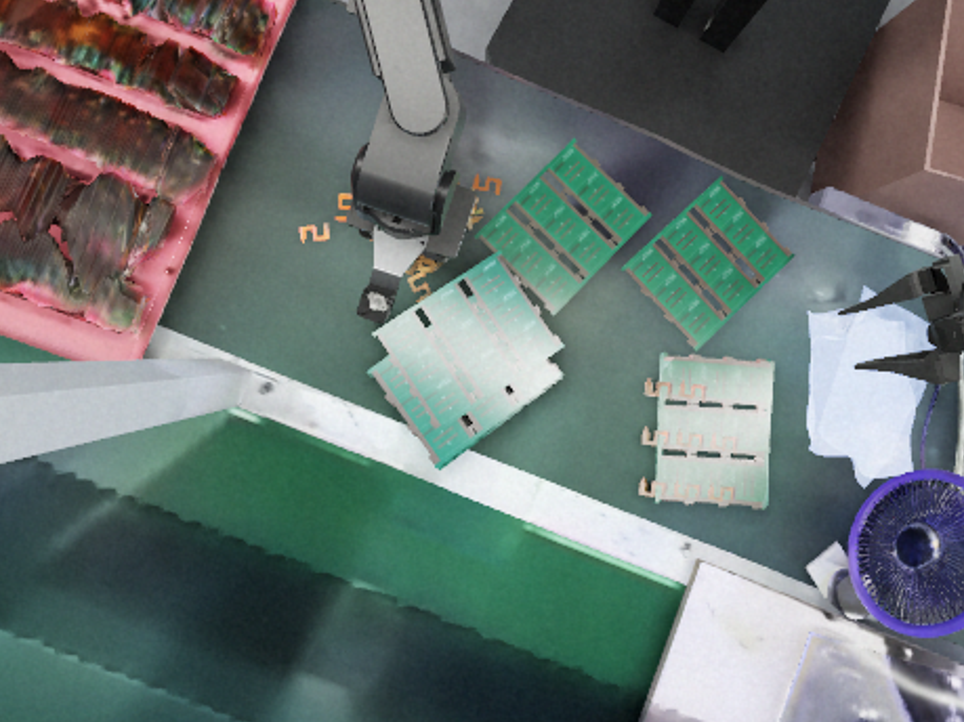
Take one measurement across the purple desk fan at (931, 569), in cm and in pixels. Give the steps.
Real size ~ 13.8 cm
Edge pixels: (907, 472), (948, 633)
Size in the image = sqrt((948 - 907)**2 + (633 - 472)**2) = 166 px
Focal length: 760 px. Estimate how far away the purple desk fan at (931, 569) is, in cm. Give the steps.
Distance from the camera = focal length * real size / size in the image = 760 * 13.8 / 166 = 63.2 cm
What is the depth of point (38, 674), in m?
0.700
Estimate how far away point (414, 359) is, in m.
0.733
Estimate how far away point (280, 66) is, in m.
0.780
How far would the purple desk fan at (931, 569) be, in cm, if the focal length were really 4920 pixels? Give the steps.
Distance from the camera = focal length * real size / size in the image = 4920 * 13.8 / 166 = 409.0 cm
